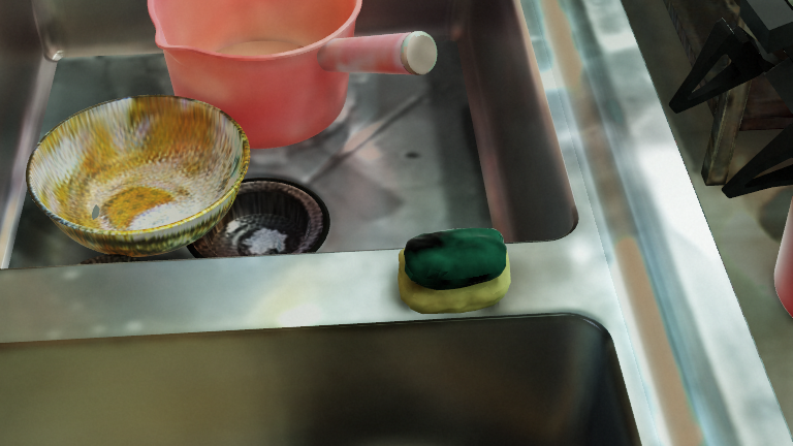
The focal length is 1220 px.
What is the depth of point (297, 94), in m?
1.013
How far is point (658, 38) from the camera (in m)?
2.213
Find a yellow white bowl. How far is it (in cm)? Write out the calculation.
Pixel: (143, 146)
Edges: (26, 176), (244, 176)
Apparent size = 244 - 26 = 218 px
Actual size: about 16.9 cm
Distance = focal length * actual size / apparent size = 1220 * 16.9 / 218 = 94.6 cm
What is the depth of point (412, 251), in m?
0.641
